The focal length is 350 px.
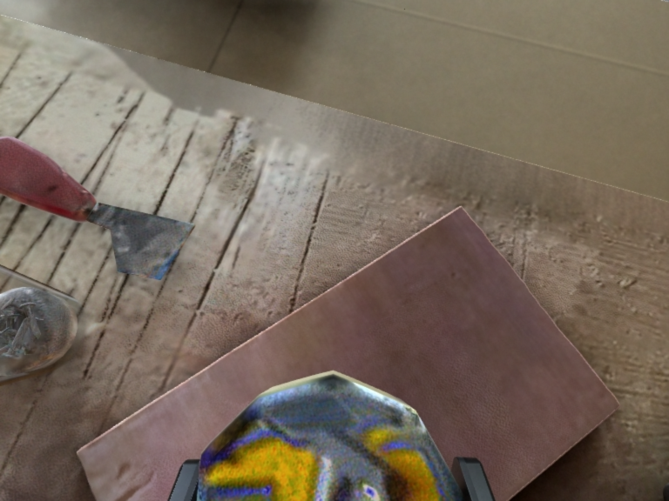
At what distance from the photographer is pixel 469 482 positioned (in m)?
0.10

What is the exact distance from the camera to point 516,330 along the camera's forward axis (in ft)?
0.64

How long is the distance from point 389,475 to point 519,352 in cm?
12.9

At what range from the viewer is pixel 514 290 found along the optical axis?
200 mm

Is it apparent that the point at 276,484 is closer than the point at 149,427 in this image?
Yes

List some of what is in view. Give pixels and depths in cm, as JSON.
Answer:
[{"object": "red handled putty knife", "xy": [154, 247], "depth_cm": 20.3}]

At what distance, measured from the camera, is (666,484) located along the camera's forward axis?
0.596 ft

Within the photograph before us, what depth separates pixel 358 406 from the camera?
10.1 cm

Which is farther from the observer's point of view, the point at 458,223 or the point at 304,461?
the point at 458,223

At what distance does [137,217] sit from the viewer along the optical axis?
8.33 inches

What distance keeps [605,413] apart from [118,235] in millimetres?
289

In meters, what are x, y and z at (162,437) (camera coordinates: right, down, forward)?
(-0.087, 0.095, 0.176)

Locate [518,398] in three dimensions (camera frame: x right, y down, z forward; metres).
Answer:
(0.098, 0.079, 0.184)

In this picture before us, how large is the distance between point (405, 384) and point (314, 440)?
0.324ft

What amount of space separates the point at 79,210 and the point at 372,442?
215mm

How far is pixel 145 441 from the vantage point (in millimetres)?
175

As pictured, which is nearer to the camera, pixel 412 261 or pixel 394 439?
pixel 394 439

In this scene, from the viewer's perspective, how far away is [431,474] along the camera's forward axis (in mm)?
96
